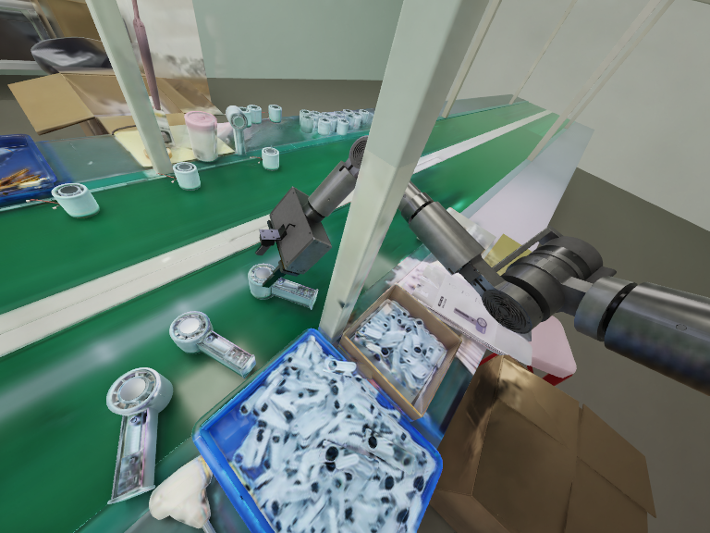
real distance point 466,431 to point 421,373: 489 mm
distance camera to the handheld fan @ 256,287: 507 mm
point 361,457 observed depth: 356 mm
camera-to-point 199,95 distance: 1246 mm
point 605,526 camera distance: 597 mm
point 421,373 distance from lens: 480 mm
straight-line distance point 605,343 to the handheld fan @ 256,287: 541 mm
